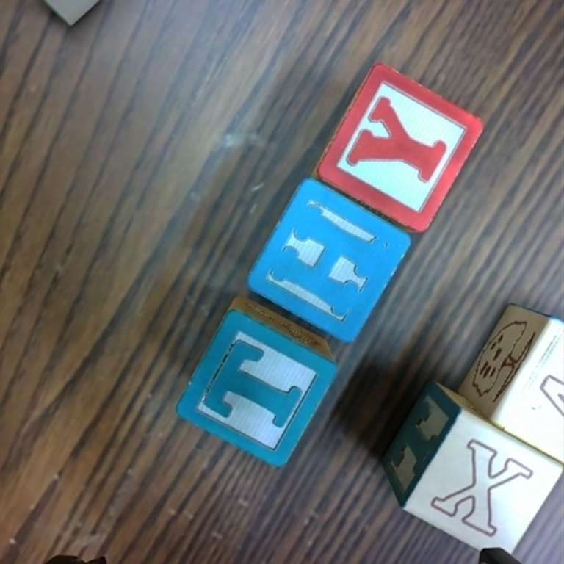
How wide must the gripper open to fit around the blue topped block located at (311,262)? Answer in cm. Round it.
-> 3 centimetres.
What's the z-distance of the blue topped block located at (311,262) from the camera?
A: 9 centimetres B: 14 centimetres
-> B: 14 centimetres
